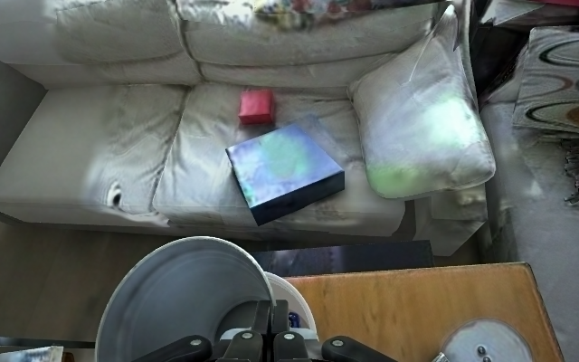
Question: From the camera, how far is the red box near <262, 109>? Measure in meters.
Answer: 1.249

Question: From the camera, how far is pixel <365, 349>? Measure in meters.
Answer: 0.121

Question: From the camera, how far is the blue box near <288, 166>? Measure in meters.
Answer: 1.066

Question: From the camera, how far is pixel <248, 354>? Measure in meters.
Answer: 0.118

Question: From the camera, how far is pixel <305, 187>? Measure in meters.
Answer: 1.020

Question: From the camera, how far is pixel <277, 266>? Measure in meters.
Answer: 0.981

